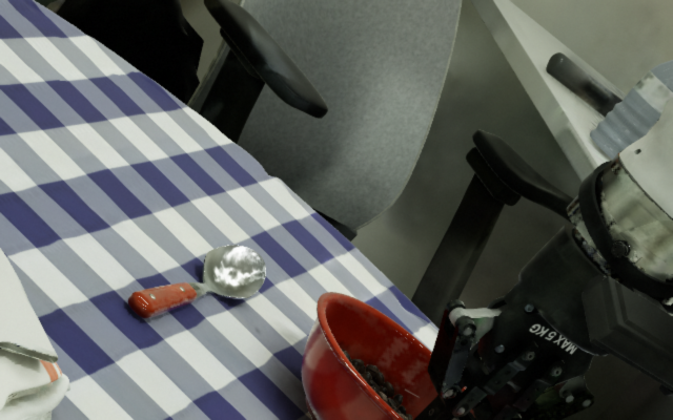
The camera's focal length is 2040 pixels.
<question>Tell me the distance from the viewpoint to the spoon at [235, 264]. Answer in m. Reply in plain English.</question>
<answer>That's 1.39 meters.</answer>
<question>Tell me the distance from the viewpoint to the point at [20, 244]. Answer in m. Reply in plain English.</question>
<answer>That's 1.19 meters.</answer>
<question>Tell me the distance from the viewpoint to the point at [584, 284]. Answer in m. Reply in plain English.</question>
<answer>That's 1.24 meters.</answer>
